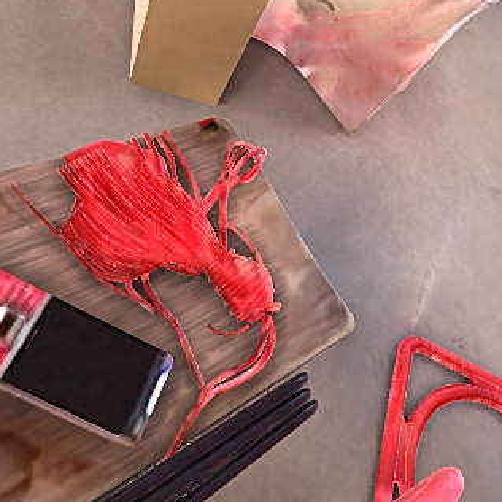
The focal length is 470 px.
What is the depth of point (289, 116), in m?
0.797
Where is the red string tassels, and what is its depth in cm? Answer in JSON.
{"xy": [124, 189], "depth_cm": 28.0}
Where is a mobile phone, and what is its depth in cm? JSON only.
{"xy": [73, 364], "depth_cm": 22.7}
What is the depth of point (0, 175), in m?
0.273
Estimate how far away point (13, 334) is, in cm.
22.3
